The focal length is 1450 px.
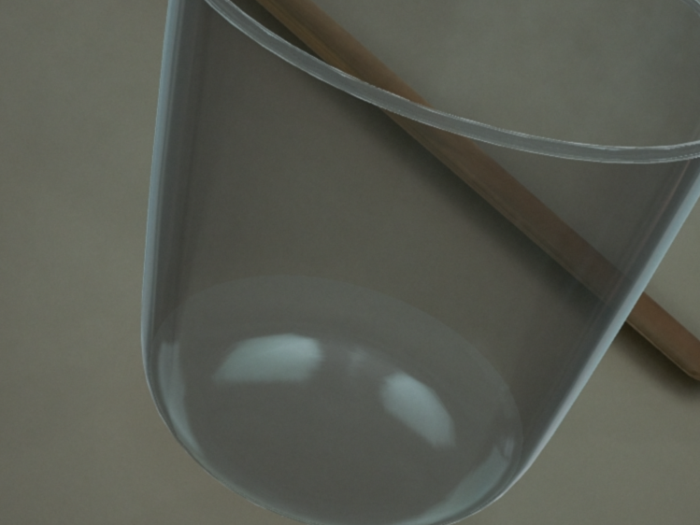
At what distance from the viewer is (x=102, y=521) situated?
0.189 m

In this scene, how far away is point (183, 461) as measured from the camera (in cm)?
20.2

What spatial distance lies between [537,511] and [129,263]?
7.7cm

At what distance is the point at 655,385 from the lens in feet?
0.814

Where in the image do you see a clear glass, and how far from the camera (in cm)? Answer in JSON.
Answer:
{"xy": [432, 180], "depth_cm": 15.4}

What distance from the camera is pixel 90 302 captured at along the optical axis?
0.743 feet

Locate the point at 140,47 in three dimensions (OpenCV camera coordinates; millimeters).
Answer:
(-43, -44, 301)

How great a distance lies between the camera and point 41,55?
0.942 feet

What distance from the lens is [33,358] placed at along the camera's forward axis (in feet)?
0.696

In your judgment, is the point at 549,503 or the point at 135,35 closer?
the point at 549,503

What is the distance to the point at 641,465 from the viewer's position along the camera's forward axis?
0.228 meters

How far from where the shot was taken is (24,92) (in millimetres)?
274

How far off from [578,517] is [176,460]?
6.0 centimetres

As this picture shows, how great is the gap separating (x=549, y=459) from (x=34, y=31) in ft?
0.461

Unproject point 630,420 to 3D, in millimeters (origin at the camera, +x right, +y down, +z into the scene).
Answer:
(46, 26, 237)

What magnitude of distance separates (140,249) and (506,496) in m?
0.074
